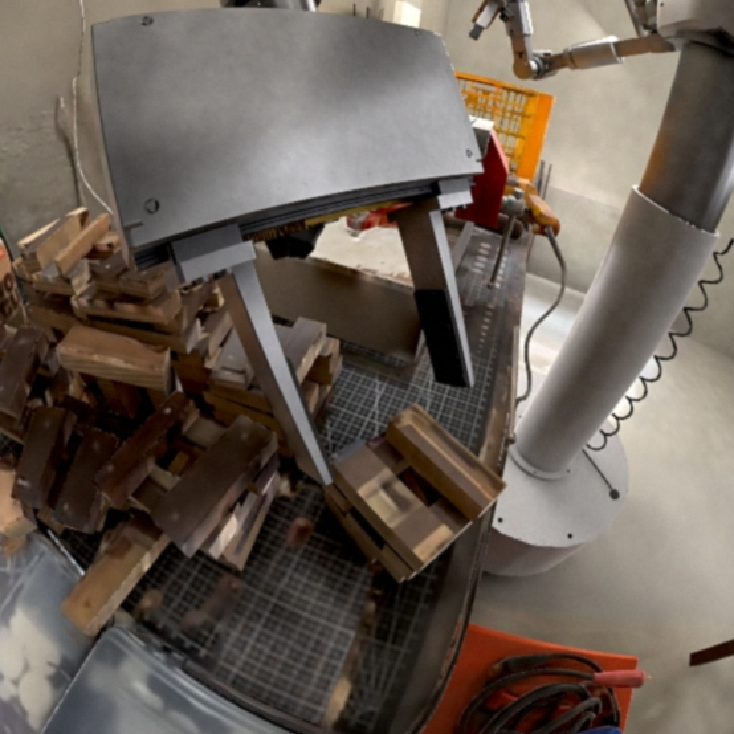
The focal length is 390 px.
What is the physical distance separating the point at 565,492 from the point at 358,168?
83.9 cm

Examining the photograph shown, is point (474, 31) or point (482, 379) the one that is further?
point (474, 31)

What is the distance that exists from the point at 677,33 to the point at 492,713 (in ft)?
3.251

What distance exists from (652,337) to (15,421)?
736 millimetres

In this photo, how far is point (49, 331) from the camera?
9.25 inches

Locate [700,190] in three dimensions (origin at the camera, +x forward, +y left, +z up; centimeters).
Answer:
(33.4, -43.3, 22.3)

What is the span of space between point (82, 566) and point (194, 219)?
0.751ft

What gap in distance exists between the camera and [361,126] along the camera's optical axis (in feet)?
0.421

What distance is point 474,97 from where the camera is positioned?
588 millimetres

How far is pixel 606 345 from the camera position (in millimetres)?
540

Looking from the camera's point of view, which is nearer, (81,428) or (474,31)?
(81,428)

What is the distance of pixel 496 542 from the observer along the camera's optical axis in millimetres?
718

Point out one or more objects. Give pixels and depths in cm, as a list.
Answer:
- orange equipment (522, 675): 40.1 cm
- yellow plastic basket (538, 110): 55.7 cm
- light brown wooden block (106, 575): 14.6 cm

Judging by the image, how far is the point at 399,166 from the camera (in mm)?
141

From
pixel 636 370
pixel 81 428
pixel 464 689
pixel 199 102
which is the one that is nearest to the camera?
pixel 199 102

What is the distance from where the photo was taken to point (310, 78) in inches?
4.46

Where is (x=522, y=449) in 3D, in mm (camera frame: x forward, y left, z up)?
(792, -339, -185)

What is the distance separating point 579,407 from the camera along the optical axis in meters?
0.631
